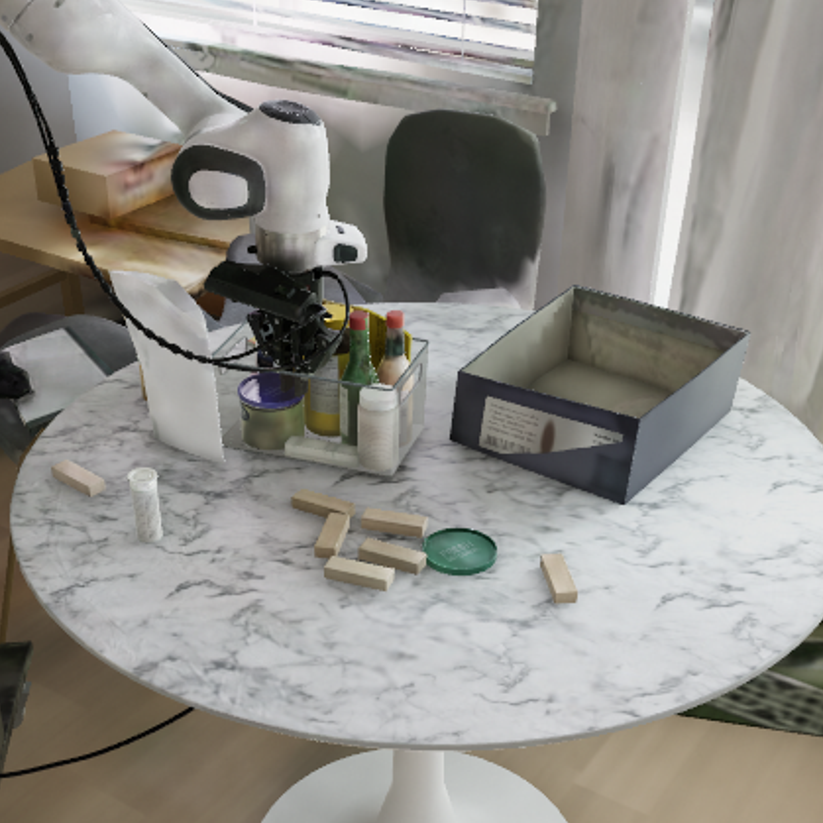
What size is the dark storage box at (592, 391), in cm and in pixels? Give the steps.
Physical span: about 33.6 cm
Edges: (473, 359), (714, 425)
Apparent span = sqrt((714 - 473)^2 + (425 - 359)^2) = 250 px
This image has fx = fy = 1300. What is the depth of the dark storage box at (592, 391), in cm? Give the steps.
Depth = focal length * physical span / apparent span = 1300 * 33.6 / 250 = 174.7 cm
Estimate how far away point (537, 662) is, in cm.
135.1
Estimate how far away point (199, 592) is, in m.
1.457
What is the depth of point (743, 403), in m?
1.810
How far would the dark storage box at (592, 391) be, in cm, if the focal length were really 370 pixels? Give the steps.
Depth = focal length * physical span / apparent span = 370 * 33.6 / 250 = 49.7 cm
